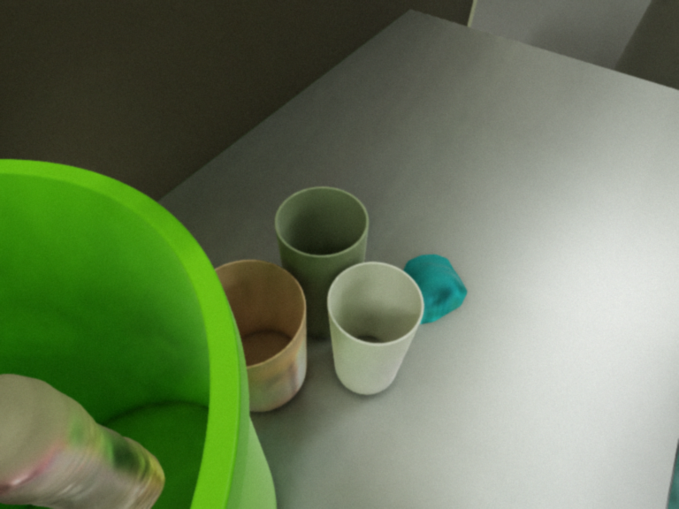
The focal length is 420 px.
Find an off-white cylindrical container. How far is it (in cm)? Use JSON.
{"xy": [370, 362], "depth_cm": 38.8}
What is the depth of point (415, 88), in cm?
84.9
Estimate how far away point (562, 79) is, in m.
0.875
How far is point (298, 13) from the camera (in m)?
0.739
